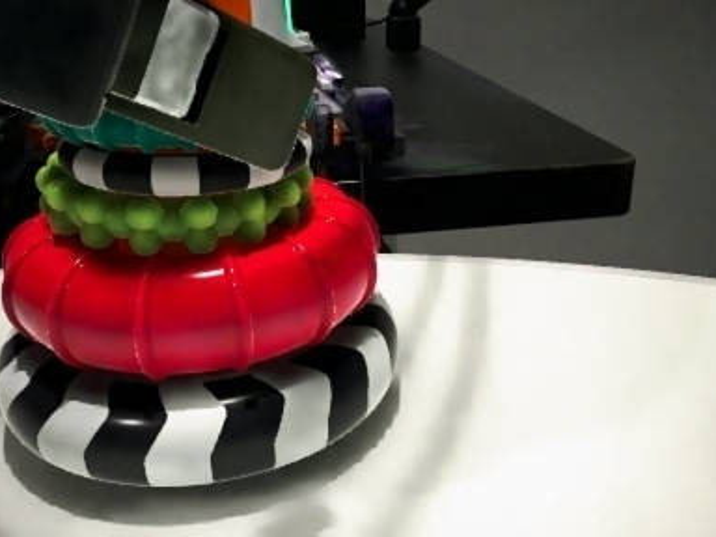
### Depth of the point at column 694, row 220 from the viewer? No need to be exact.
143 cm.

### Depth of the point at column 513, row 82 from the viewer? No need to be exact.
158 cm.

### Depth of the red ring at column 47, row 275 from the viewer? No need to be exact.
16 cm.

